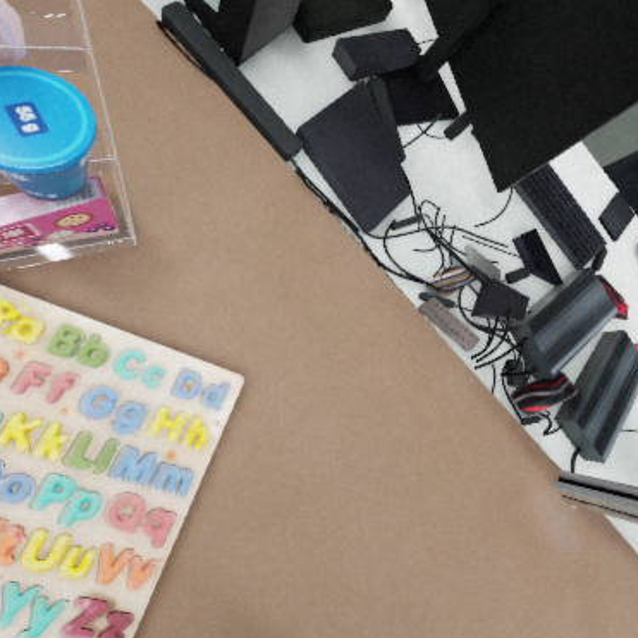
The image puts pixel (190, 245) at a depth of 55.1 cm.
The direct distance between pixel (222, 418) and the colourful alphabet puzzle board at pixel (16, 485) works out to 19.6 cm.
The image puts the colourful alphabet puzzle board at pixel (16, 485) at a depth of 46.3 cm.
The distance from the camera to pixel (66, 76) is 52.5 cm.
